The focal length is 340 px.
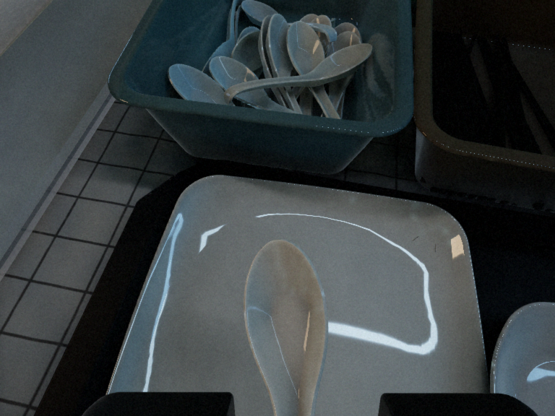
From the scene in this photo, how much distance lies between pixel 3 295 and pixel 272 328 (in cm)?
23.9

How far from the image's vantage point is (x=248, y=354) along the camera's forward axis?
237mm

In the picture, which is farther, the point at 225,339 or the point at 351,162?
the point at 351,162

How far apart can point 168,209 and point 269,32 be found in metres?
0.196

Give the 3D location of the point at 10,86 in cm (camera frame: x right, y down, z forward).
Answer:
(-18.8, -8.6, 24.2)

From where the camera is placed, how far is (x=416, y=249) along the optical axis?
273 millimetres

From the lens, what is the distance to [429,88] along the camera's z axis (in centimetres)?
25.3

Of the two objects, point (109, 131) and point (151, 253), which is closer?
point (151, 253)

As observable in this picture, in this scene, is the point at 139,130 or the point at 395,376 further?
the point at 139,130

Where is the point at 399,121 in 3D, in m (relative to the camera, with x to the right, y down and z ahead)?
(0.083, -0.059, 0.235)

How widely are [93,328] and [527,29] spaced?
21.07 inches

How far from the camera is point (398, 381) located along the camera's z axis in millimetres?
229

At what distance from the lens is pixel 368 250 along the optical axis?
0.276 m

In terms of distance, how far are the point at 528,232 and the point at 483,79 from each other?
0.194 m

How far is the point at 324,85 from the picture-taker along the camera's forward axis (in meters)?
0.380

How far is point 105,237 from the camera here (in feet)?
0.964

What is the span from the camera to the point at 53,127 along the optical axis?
294 millimetres
